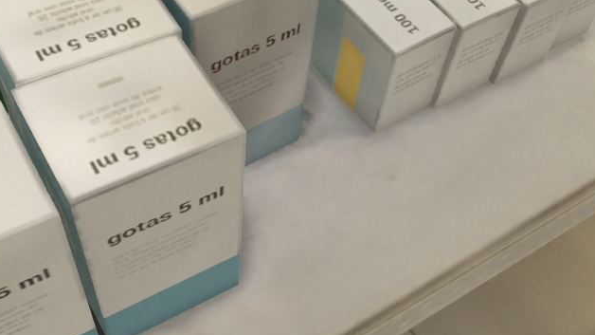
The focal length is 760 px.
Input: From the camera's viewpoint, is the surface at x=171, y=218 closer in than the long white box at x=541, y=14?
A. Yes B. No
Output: A. Yes
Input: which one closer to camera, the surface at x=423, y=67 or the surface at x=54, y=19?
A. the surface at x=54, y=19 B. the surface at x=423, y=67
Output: A. the surface at x=54, y=19
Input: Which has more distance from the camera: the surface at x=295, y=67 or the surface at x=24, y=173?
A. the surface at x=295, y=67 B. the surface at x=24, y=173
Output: A. the surface at x=295, y=67
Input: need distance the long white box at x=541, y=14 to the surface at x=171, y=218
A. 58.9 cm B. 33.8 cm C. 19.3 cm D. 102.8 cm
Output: C. 19.3 cm
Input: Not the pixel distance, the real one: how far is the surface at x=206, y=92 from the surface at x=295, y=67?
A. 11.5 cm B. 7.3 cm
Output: B. 7.3 cm
